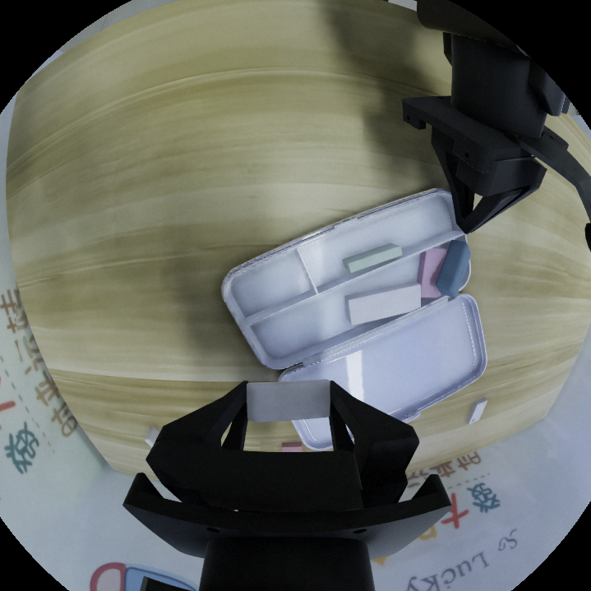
What's the hand-relative offset to the blue eraser @ (454,260)?
Right 13.0 centimeters, then up 8.1 centimeters, then forward 3.9 centimeters.
What's the offset between my fingertips and the pale green eraser @ (360,264), per axis of my own frame?
Right 5.0 centimeters, then up 7.3 centimeters, then forward 4.1 centimeters.
